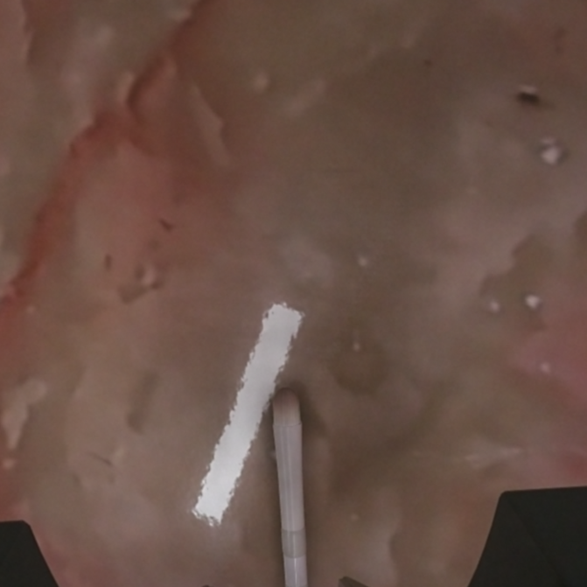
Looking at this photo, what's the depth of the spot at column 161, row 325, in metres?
Approx. 0.193m.
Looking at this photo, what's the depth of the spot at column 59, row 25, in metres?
Approx. 0.200m.
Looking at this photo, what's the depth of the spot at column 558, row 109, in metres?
Approx. 0.148m.
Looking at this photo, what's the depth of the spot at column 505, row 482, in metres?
Approx. 0.158m.
